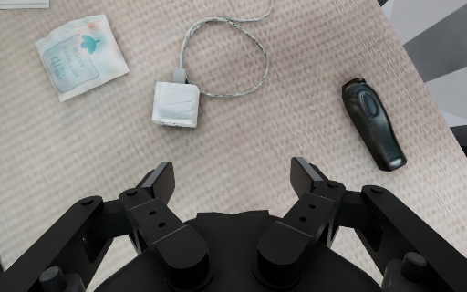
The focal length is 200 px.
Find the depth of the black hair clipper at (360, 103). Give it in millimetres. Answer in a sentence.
From the lens, the black hair clipper at (360, 103) is about 251 mm away.

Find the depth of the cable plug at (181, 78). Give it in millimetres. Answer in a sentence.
From the lens, the cable plug at (181, 78) is about 259 mm away.

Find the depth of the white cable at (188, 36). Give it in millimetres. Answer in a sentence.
From the lens, the white cable at (188, 36) is about 267 mm away.

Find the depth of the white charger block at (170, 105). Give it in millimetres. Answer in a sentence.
From the lens, the white charger block at (170, 105) is about 246 mm away.

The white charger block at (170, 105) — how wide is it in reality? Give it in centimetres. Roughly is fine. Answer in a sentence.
The physical width of the white charger block at (170, 105) comes out to 5 cm.

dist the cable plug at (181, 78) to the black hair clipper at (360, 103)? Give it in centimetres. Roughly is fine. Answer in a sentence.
The real-world distance between the cable plug at (181, 78) and the black hair clipper at (360, 103) is approximately 23 cm.

